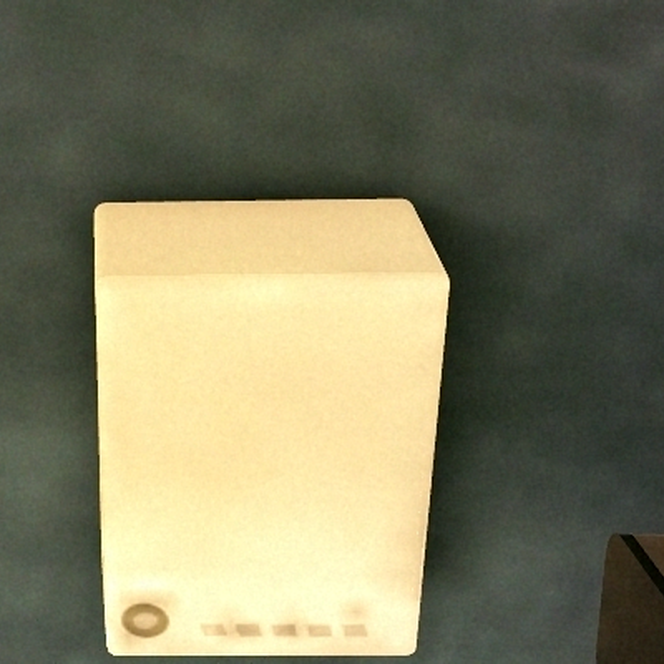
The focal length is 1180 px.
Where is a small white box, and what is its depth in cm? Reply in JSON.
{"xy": [329, 317], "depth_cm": 16.9}
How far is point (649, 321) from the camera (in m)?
0.20
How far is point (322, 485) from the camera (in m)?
0.18
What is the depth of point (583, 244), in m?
0.19
